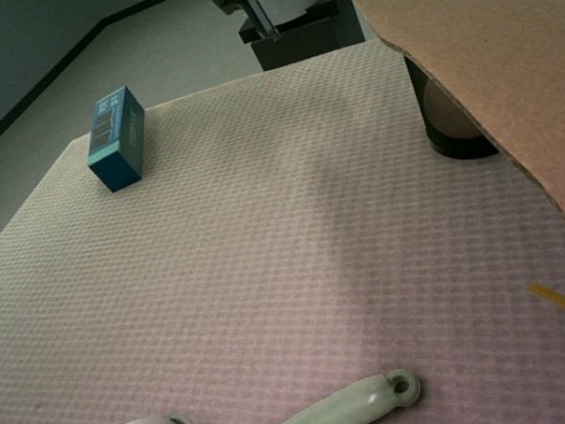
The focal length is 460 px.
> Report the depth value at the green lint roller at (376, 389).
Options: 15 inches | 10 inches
10 inches
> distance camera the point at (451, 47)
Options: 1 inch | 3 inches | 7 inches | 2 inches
7 inches
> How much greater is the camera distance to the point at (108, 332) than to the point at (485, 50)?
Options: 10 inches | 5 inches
10 inches
